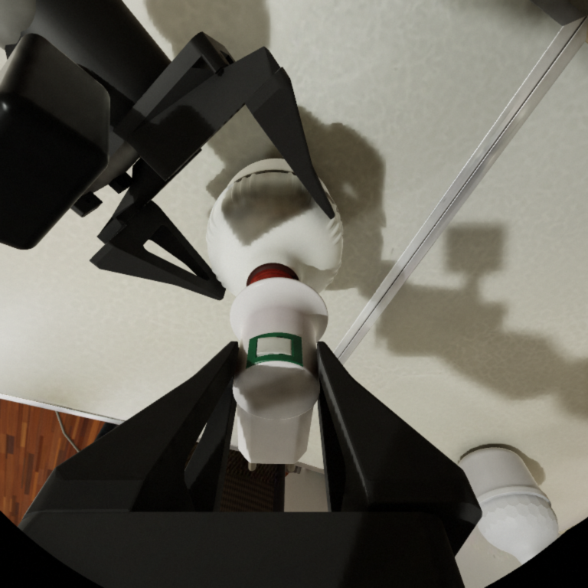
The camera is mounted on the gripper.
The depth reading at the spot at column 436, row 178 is 28.2 cm.
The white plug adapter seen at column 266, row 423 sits 12.5 cm from the camera.
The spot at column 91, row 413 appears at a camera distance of 44.6 cm.
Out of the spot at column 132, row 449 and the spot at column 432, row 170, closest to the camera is the spot at column 132, row 449.
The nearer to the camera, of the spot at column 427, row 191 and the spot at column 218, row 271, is the spot at column 218, row 271.
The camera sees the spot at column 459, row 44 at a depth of 23.1 cm.
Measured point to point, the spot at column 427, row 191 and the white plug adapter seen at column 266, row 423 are 25.6 cm apart.
